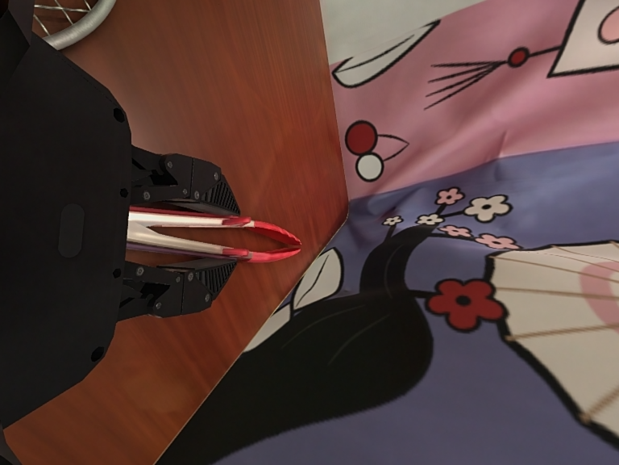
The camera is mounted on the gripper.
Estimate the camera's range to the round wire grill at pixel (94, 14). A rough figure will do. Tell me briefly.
Roughly 13 cm from the viewpoint.
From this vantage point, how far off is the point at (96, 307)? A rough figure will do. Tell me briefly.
Roughly 6 cm from the viewpoint.
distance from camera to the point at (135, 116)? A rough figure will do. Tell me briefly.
Close to 16 cm.
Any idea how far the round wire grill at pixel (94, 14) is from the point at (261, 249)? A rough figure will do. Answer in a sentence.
It comes to 22 cm.
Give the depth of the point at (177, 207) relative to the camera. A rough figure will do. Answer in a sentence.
It's about 19 cm away.
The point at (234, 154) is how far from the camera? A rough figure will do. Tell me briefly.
Estimated at 24 cm.
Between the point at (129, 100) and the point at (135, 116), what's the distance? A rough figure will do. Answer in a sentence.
That's roughly 1 cm.
